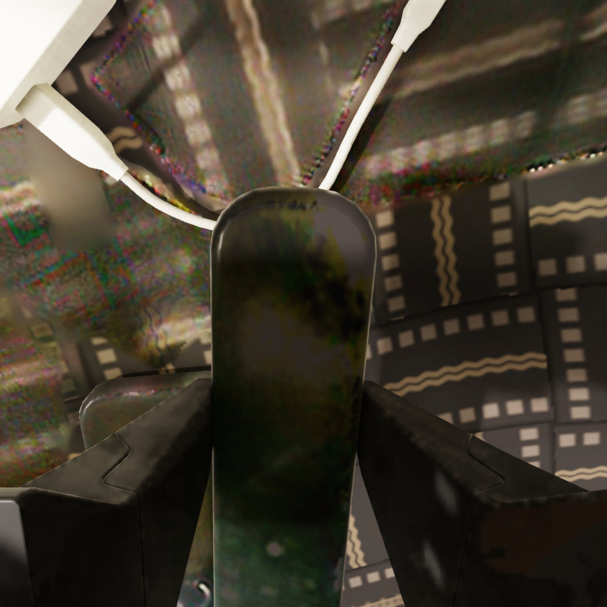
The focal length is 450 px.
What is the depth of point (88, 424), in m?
0.155
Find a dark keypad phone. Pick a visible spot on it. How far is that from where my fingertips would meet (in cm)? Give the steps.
Where the fingertips would meet: at (277, 400), depth ≈ 10.8 cm
Dark keypad phone: at (298, 288), depth ≈ 8.8 cm
Ahead = object depth - fingertip depth = 8.8 - 10.8 = -2.0 cm
Right of the fingertips ≈ 0.4 cm
Down from the fingertips ≈ -2.6 cm
Total distance = √(ahead² + right² + down²) = √((-2.0)² + 0.4² + (-2.6)²) = 3.3 cm
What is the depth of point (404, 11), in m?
0.118
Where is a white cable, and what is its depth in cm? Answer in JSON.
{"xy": [81, 146], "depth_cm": 12.5}
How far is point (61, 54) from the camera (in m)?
0.116
